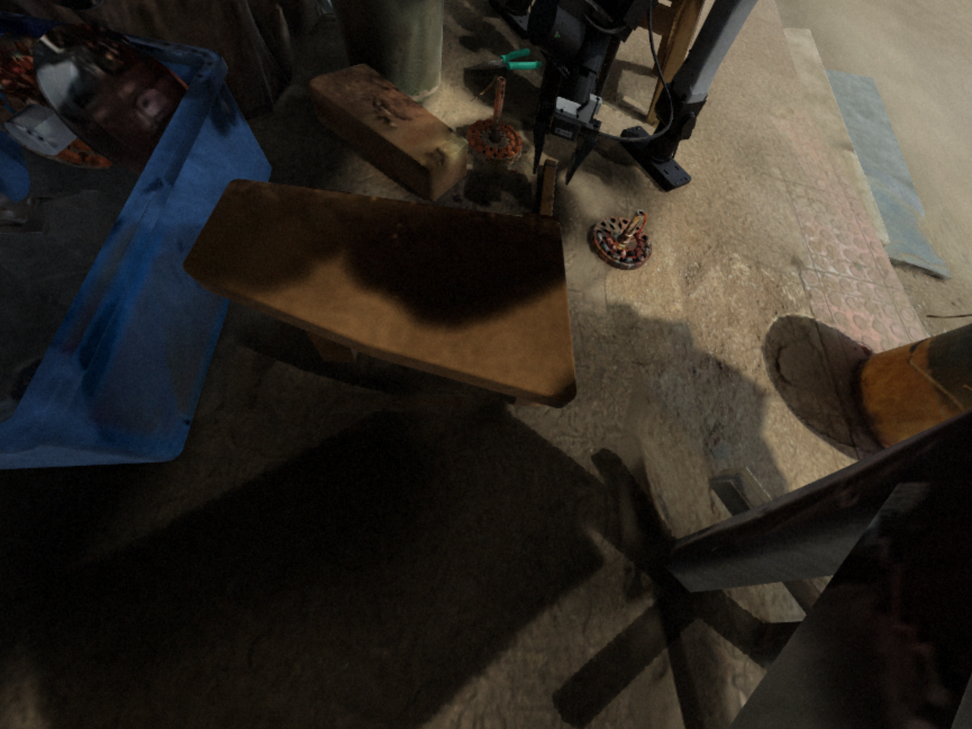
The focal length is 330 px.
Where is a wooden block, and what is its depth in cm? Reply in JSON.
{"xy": [379, 101], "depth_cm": 61.6}
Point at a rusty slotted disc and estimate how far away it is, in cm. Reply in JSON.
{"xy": [635, 242], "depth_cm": 68.4}
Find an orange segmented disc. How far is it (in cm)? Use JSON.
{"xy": [489, 132], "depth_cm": 73.2}
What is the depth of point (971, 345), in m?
0.517
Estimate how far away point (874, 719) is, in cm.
10.1
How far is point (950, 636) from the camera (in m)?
0.108
